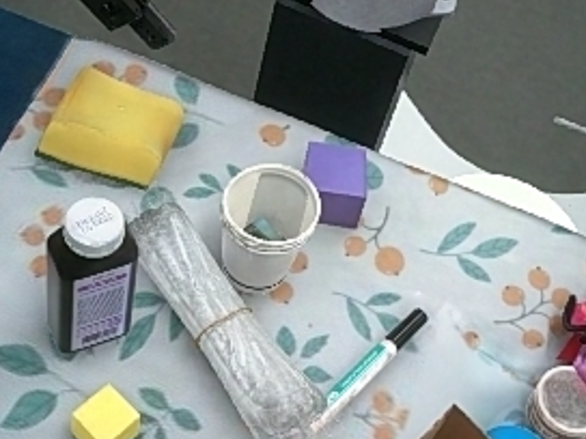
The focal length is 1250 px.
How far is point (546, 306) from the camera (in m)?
1.08
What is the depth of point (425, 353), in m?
1.03
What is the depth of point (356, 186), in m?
1.04
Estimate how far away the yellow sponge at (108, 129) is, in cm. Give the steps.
Real size: about 10.0 cm
Opposite edges: (56, 108), (167, 154)
Size in pixels = sqrt((167 - 56)^2 + (154 - 108)^2) = 120 px
Depth = focal length * real size / size in pixels = 1250 * 10.0 / 120 = 104.2 cm
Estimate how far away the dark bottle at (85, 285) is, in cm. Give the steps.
Real size: about 6.4 cm
Opposite edges: (45, 285), (135, 285)
Size in pixels = 135 - 45 = 90 px
Depth = focal length * real size / size in pixels = 1250 * 6.4 / 90 = 88.9 cm
